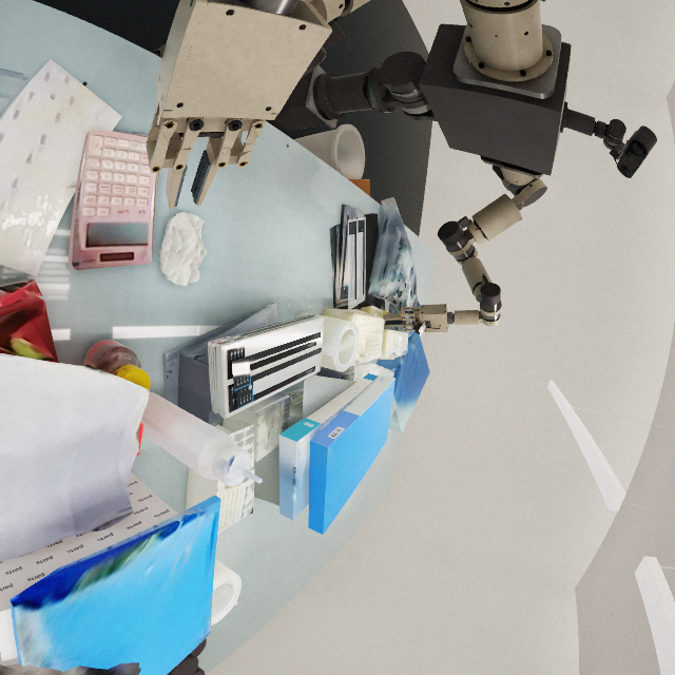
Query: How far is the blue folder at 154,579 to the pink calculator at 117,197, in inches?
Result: Just about 18.0 inches.
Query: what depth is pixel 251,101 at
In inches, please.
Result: Estimated at 7.1 inches.
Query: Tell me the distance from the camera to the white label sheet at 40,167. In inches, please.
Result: Estimated at 10.0 inches.
